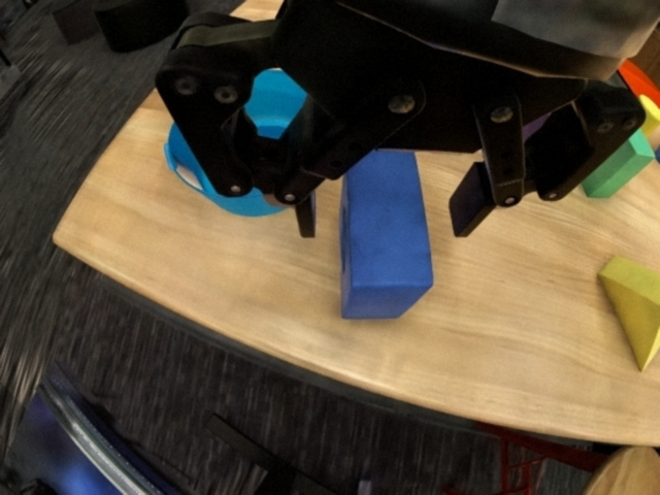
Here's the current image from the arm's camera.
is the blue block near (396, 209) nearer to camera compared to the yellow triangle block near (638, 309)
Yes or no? yes
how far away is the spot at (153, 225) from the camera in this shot 232 mm
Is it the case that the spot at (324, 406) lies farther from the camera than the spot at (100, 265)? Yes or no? yes
